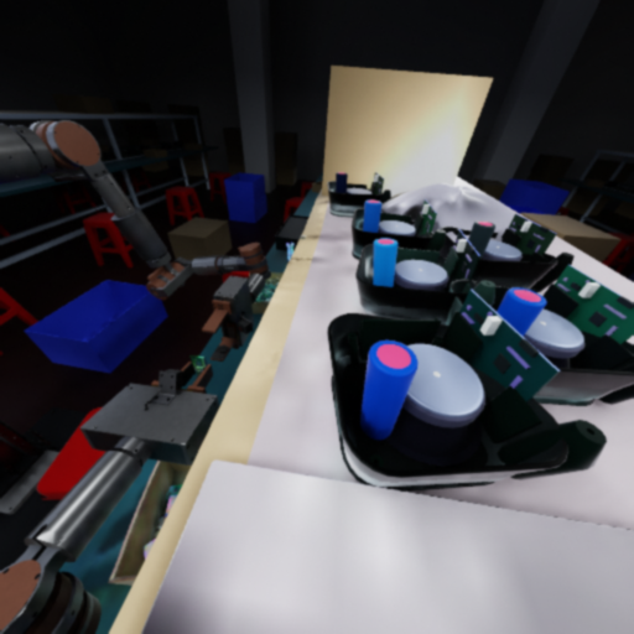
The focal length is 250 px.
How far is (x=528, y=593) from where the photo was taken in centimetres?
10.4

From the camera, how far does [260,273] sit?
0.696 meters

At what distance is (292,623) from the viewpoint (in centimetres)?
9.4

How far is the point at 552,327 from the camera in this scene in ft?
0.643

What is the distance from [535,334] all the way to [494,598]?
162mm

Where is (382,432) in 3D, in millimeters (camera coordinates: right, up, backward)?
(38, -67, -144)

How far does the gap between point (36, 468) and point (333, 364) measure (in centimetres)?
123.8

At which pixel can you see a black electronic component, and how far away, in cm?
[346,207], 48.9 cm

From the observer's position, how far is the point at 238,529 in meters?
0.114

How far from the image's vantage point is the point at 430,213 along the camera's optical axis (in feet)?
1.131

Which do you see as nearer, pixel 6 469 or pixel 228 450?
pixel 228 450

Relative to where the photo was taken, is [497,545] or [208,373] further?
[208,373]

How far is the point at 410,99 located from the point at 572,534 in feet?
2.138

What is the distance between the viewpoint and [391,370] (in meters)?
0.109

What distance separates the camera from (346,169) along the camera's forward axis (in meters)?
0.577

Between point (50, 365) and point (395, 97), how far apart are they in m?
2.299

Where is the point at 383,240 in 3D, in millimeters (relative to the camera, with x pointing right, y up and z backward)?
(64, 73, -240)

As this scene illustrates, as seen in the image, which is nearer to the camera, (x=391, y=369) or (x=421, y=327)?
(x=391, y=369)
